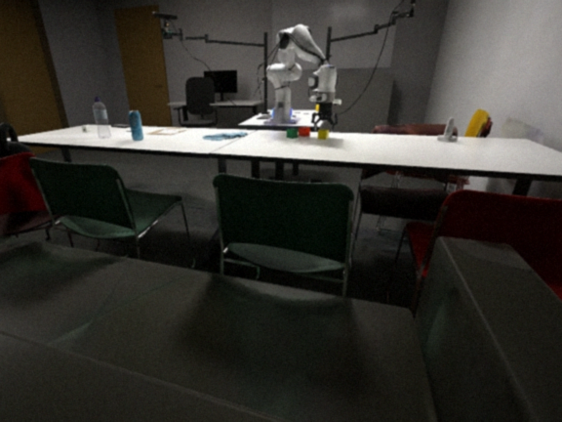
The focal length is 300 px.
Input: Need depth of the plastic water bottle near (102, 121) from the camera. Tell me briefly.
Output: The camera is separated from the plastic water bottle near (102, 121) by 171.1 centimeters.
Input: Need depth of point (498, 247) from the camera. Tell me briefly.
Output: The camera is separated from point (498, 247) by 82.6 centimeters.
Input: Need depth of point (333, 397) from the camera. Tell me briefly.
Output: The camera is separated from point (333, 397) by 70.1 centimeters.
